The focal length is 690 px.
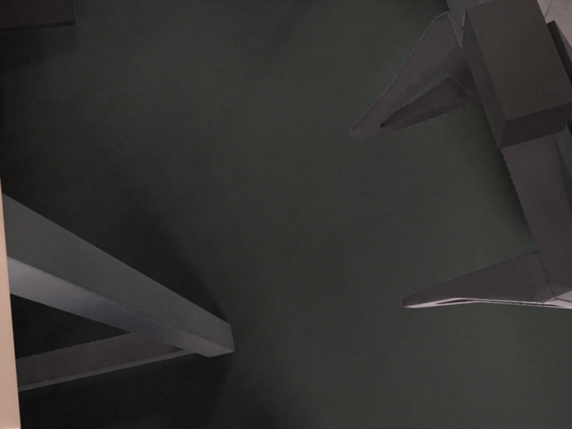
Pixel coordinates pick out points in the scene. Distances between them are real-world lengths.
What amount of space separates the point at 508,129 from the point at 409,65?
0.367ft

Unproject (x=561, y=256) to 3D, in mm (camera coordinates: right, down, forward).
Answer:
(108, 16, 271)

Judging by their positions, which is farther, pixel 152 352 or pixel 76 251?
pixel 152 352

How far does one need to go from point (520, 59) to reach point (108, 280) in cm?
39.1

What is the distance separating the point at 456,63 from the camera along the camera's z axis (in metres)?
0.318

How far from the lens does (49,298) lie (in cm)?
48.7

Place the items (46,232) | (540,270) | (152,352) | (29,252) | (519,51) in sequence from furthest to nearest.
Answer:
(152,352) → (46,232) → (29,252) → (540,270) → (519,51)

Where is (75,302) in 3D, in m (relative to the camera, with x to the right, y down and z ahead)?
(-0.156, 0.065, 0.513)

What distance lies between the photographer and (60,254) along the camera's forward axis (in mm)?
453

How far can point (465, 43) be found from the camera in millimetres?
244

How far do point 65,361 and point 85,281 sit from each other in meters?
0.448

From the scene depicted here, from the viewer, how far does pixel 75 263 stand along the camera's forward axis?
475mm

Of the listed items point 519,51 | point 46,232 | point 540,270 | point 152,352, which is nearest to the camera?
point 519,51

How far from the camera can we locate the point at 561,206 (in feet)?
0.901

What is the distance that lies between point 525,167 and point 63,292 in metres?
0.329

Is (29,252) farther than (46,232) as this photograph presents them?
No

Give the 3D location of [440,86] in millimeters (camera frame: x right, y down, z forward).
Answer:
(80, -66, 358)

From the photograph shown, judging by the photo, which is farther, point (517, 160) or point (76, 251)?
point (76, 251)

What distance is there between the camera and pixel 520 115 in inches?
8.43

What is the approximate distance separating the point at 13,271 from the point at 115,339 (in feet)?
1.624

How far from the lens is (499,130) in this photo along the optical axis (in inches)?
8.96

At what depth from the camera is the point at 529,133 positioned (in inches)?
9.04

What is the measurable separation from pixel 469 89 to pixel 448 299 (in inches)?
4.24
